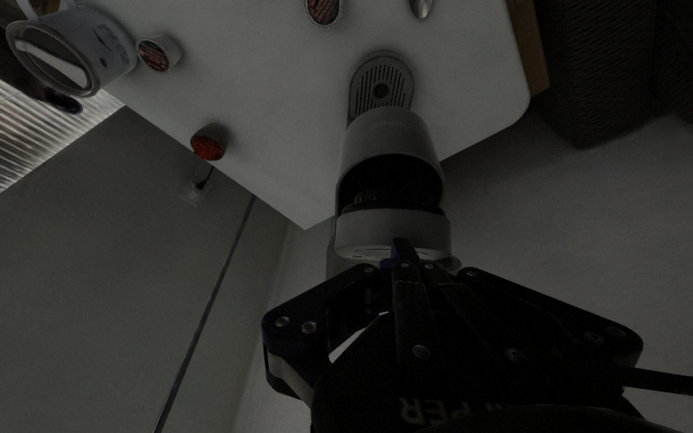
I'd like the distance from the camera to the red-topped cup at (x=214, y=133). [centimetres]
47.6 centimetres
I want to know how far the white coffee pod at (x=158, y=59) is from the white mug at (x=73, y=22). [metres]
0.095 metres
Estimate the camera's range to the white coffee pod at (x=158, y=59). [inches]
15.0 inches
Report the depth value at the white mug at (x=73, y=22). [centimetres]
33.6 centimetres
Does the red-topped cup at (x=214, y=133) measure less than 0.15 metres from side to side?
yes
